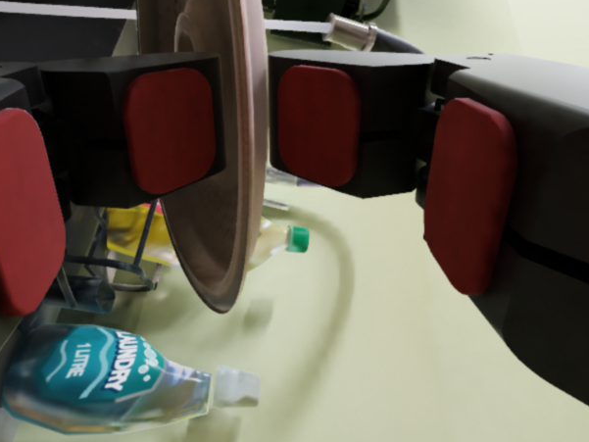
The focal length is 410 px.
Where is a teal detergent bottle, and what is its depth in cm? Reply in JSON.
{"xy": [63, 376], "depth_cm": 40.9}
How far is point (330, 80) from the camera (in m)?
0.112
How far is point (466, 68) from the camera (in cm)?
9.1
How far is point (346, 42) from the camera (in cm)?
33.7
